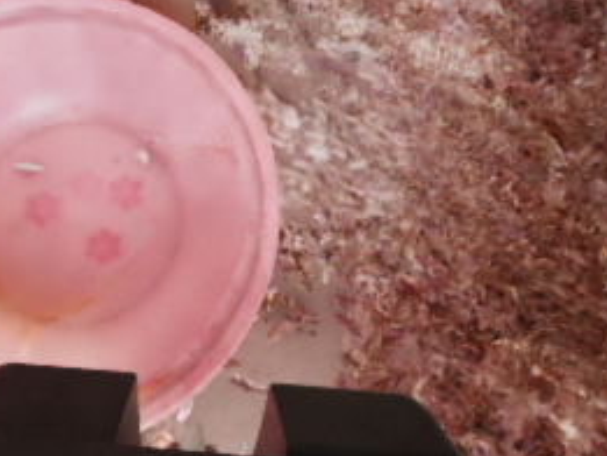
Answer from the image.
am i right that pixel [503, 198] is further from camera than the pink plastic basin seen at [187, 231]
True or false? True
am i right that pixel [119, 205] is further from camera than pixel [231, 157]
True or false? True
am i right that pixel [96, 294] is further from camera than pixel [394, 368]
True or false? False
am i right that pixel [84, 319] is further from camera than pixel [350, 315]
True or false? False
What's the 3D distance pixel [96, 294] to pixel [503, 198]? 44.1cm
Measure how far the pink plastic basin seen at [187, 231] and pixel [394, 368] are from each other. 25.4cm
If you measured straight from pixel [84, 319] to pixel [119, 205] with a ruler, what would you get? 12.6cm
